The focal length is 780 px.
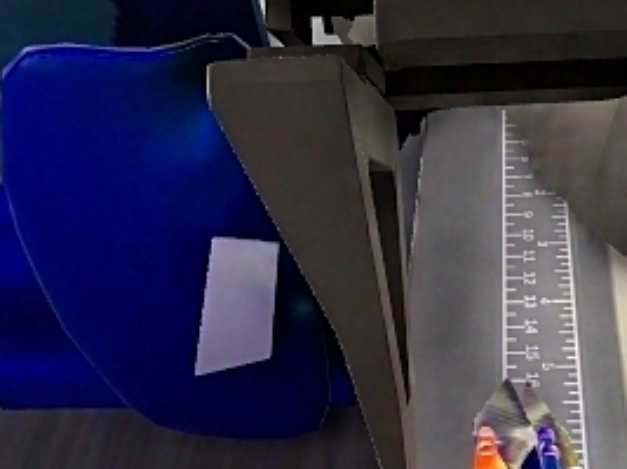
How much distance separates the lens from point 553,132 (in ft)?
0.975

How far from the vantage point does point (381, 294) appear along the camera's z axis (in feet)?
0.412

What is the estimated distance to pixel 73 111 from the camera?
665 millimetres

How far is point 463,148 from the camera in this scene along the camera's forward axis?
1.019 feet

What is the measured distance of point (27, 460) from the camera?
3.780 feet

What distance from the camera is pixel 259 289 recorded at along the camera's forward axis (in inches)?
28.49

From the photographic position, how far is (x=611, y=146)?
28.6 cm

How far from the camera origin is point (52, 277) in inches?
32.59

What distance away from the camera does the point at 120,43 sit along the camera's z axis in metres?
0.685
